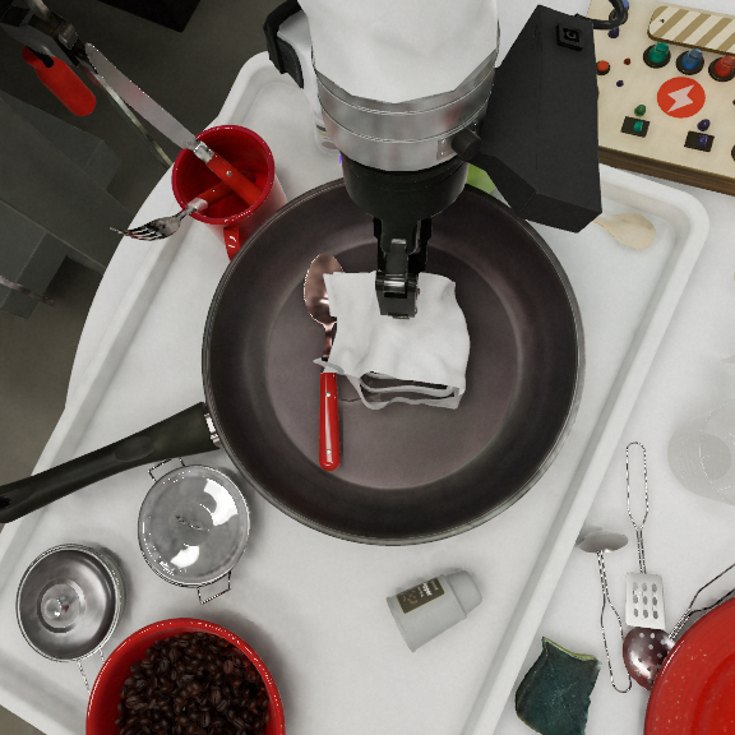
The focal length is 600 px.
gripper aperture needed for the round lidded container at (x=179, y=531) in millimeters? About 99 mm.
Need the grey cylindrical shaker at (x=449, y=608)'s length. Measure in millimeters. About 71 mm.
Along the viewing direction, how far away is the round lidded container at (x=179, y=531) in millimeters? About 513 mm.
How far does the fork at (x=200, y=203) sit from the skimmer at (x=653, y=669) in millimeters? About 530 mm.
